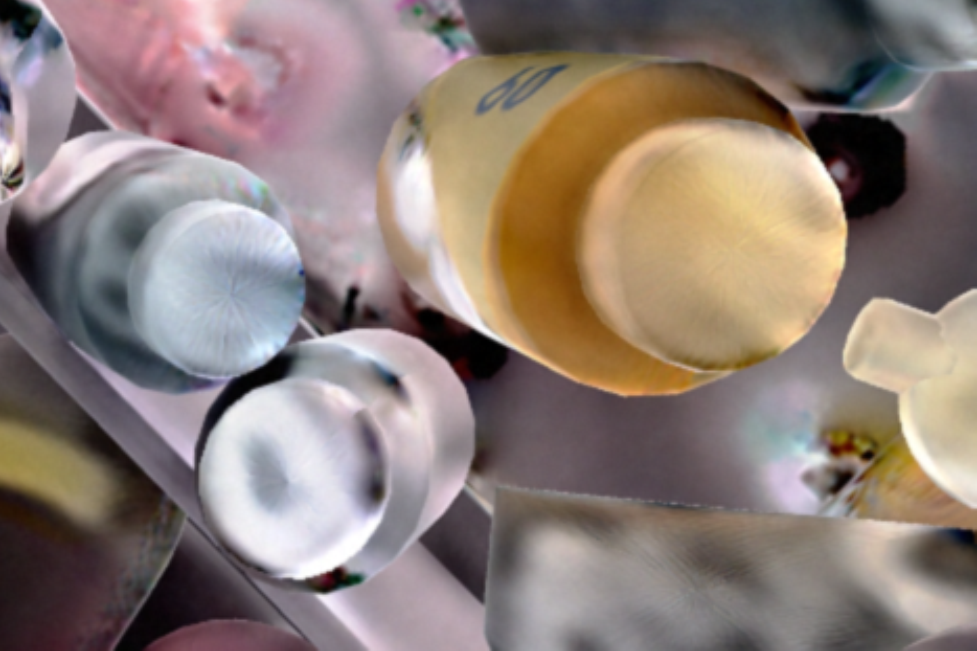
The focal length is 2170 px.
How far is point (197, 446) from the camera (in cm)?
28.9
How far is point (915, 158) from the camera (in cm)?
37.2
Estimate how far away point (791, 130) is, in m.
0.274
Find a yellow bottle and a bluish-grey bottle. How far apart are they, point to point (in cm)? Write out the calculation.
Yellow bottle: at (597, 252), depth ≈ 25.8 cm
Bluish-grey bottle: at (176, 321), depth ≈ 27.6 cm
Offset across the image ≈ 5.2 cm
Depth offset = 27.6 - 25.8 = 1.8 cm
Straight-line distance = √(offset across the image² + depth offset²) = √(5.2² + 1.8²) = 5.5 cm
